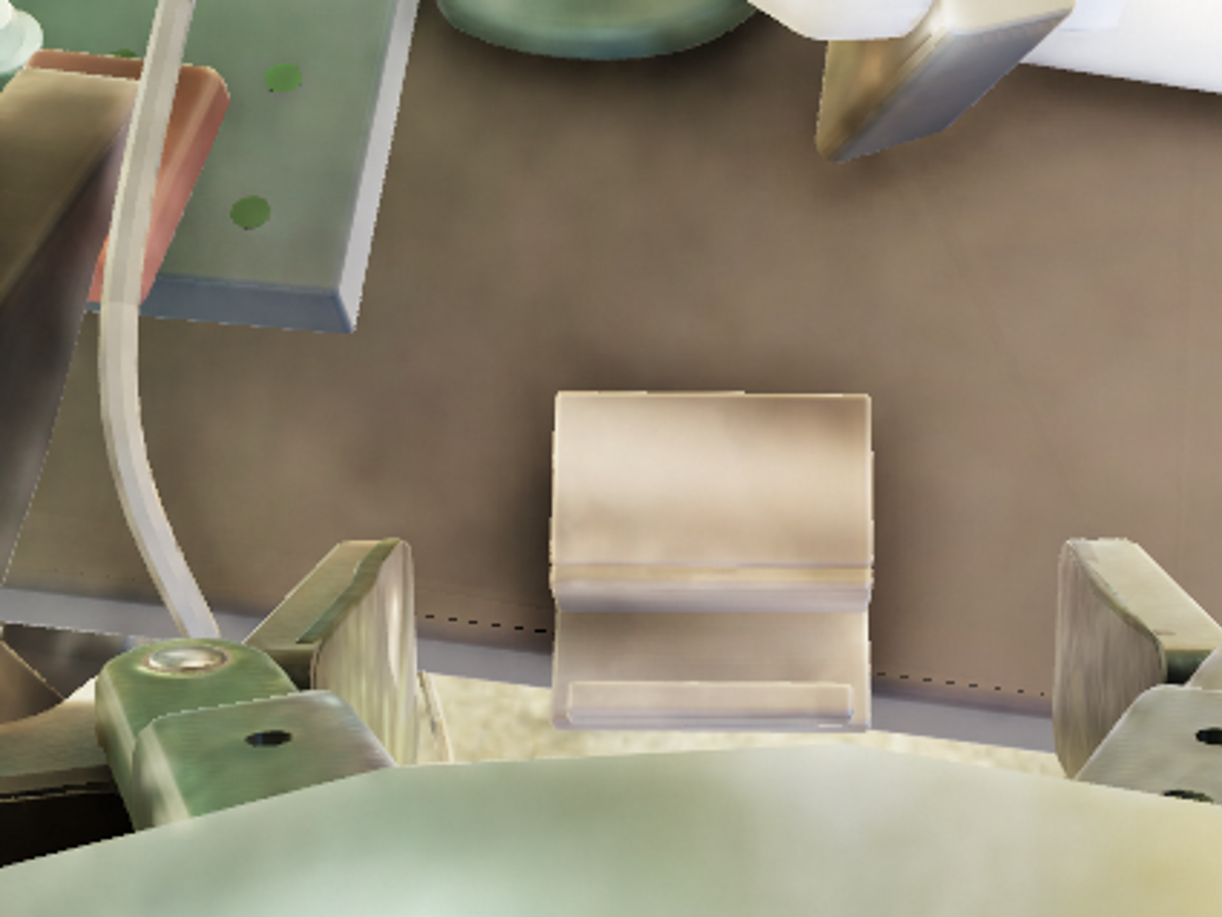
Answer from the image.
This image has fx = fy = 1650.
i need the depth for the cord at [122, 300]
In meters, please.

Around 0.210m

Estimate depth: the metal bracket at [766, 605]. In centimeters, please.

Around 22.3cm

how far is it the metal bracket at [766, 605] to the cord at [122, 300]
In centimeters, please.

Around 9.3cm

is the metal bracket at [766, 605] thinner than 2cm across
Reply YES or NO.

NO

